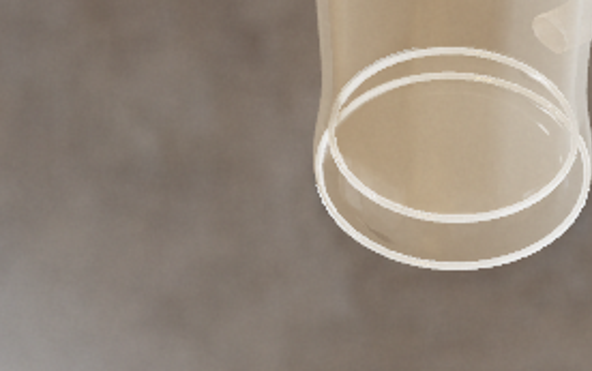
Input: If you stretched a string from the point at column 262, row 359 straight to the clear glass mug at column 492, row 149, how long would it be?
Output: ~10 centimeters
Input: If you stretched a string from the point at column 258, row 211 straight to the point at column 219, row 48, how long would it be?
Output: ~9 centimeters
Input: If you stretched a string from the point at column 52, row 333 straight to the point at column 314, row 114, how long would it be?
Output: ~13 centimeters
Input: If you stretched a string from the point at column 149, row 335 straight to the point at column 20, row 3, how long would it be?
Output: ~18 centimeters
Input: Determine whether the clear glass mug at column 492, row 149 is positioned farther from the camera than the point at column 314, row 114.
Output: no
